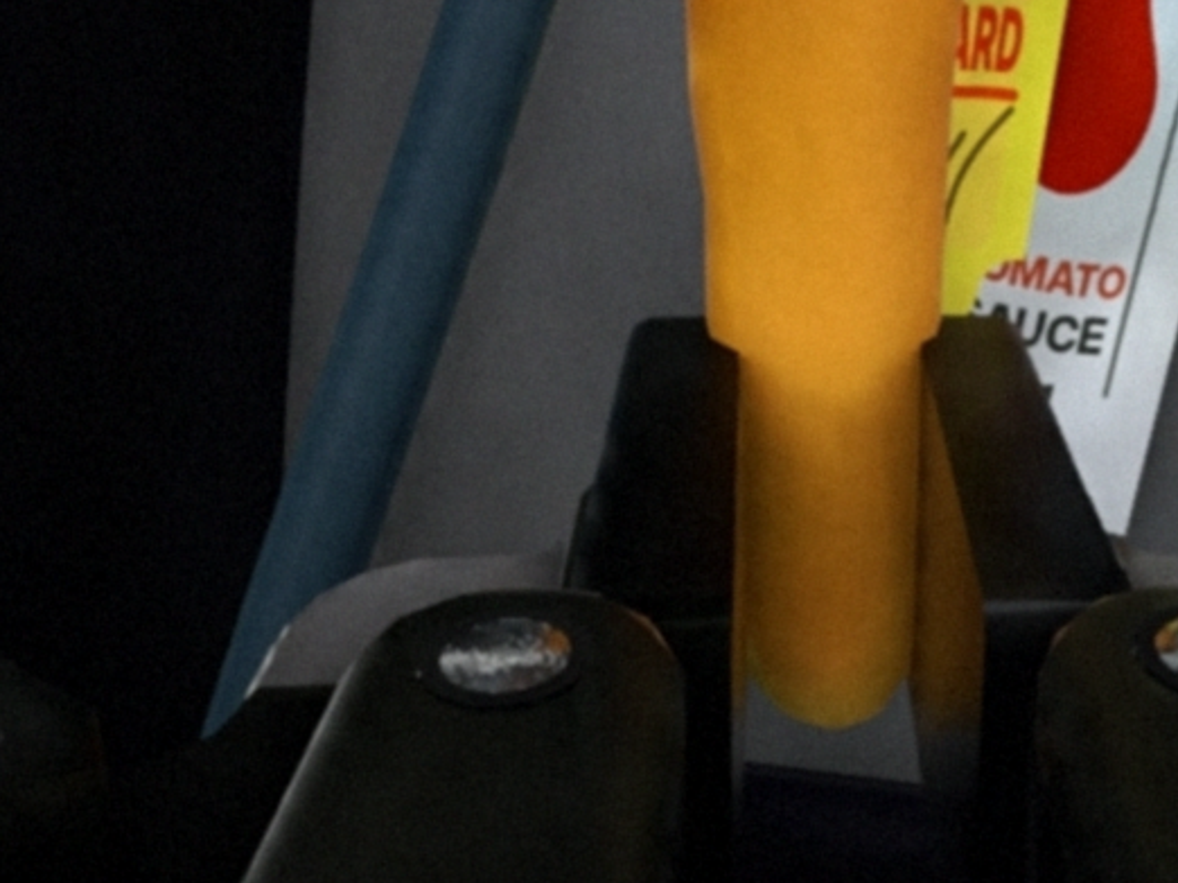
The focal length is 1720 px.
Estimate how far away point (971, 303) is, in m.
0.180
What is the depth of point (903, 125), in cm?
9.1
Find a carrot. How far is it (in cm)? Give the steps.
Pixel: (784, 161)
Opposite edges: (701, 184), (947, 184)
Size in pixels = 947 - 701 = 246 px
Real size ≈ 1.4 cm
Depth = focal length × real size / size in pixels = 1720 × 1.4 / 246 = 9.8 cm
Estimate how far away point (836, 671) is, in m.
0.096
